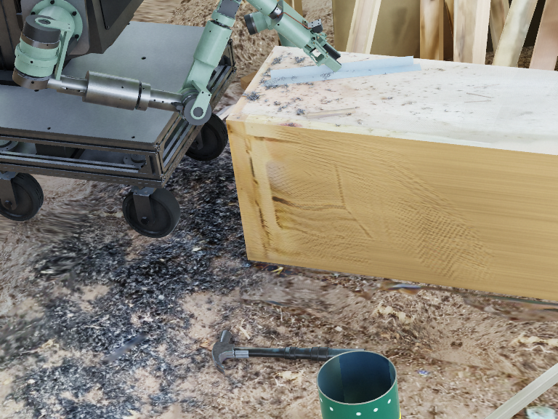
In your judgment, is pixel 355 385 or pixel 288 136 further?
pixel 288 136

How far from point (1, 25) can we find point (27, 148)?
0.320 m

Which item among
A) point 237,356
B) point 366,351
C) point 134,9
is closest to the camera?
point 366,351

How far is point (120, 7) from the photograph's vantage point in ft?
14.847

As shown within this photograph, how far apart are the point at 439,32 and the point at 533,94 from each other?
88.5 centimetres

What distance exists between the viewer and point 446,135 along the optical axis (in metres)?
4.209

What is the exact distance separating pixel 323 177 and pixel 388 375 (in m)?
0.629

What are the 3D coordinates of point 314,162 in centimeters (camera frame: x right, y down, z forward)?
(8.5, -11.1, 435.2)

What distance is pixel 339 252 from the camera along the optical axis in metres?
4.484

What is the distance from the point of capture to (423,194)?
429.1 centimetres

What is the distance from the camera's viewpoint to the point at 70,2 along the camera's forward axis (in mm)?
4327

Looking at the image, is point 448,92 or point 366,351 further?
point 448,92

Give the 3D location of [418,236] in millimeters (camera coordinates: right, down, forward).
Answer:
(331, 65, 4369)

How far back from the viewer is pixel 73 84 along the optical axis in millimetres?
4212

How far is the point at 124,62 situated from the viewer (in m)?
4.729

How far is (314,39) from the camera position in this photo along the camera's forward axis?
4417mm

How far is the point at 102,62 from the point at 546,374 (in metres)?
1.661
